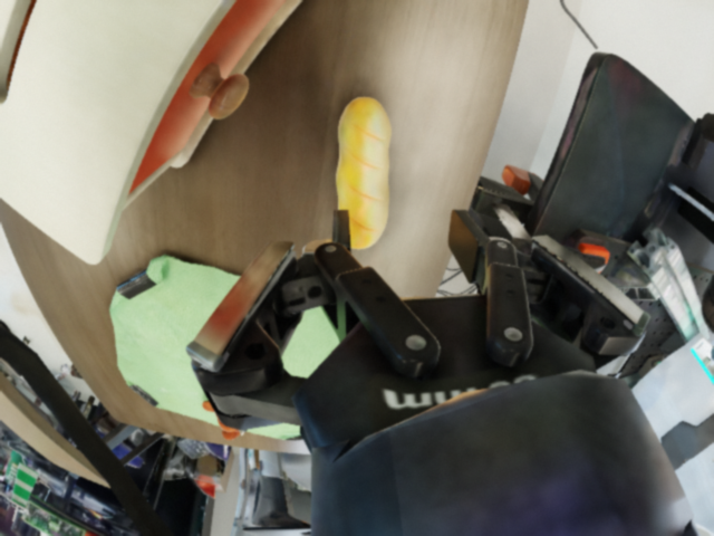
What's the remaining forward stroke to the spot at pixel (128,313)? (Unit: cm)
about 6.2 cm
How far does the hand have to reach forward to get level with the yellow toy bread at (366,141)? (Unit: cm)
about 2.6 cm
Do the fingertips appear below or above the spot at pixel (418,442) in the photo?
above
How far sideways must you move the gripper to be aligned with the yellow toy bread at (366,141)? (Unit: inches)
0.6 in left
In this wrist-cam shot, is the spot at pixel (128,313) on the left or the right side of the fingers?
left
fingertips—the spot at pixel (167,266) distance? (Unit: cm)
about 18.9 cm
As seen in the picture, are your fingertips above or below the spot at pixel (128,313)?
above
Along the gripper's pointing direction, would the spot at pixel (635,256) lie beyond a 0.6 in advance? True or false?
true
